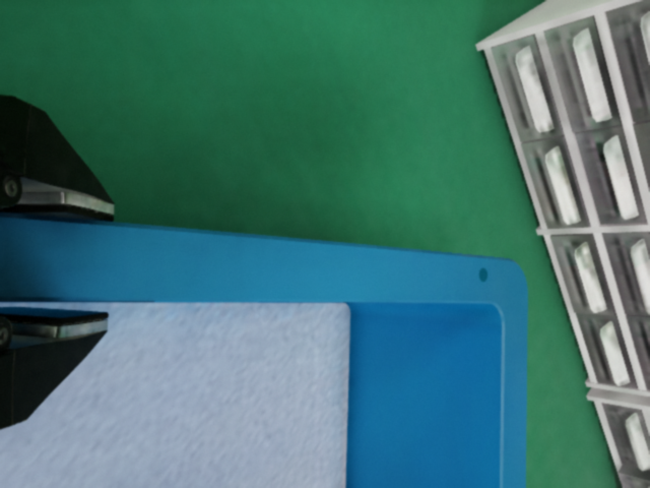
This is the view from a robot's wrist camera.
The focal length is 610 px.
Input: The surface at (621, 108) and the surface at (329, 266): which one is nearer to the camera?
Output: surface at (329, 266)
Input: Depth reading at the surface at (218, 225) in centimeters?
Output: 31.3
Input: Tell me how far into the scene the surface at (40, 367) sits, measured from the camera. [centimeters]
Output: 12.8
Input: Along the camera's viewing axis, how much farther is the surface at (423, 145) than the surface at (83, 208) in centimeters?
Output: 27.2
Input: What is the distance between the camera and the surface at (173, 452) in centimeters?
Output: 26.4
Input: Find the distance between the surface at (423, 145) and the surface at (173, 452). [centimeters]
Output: 25.8
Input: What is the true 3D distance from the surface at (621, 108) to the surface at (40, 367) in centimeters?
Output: 40.6
